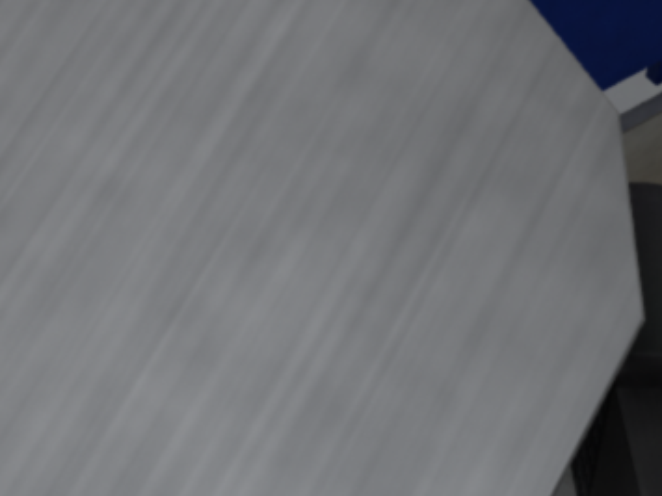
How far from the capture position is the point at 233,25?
139 millimetres

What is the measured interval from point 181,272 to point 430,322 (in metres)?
0.016

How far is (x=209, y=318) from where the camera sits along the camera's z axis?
0.420ft

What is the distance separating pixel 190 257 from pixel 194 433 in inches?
0.48

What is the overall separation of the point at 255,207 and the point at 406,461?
0.065ft

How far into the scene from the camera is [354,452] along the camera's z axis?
125 millimetres

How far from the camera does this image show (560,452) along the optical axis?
126 millimetres

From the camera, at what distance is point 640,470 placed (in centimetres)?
13.4

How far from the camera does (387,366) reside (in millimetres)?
128

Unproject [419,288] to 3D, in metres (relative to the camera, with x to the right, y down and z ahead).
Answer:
(0.006, 0.003, 0.130)

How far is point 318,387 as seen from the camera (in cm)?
12.7

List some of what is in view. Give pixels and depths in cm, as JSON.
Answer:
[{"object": "large dipper", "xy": [263, 493], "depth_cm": 12.3}]

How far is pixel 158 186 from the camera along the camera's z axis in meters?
0.132

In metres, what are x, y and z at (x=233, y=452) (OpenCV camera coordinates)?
(-0.006, 0.013, 0.124)
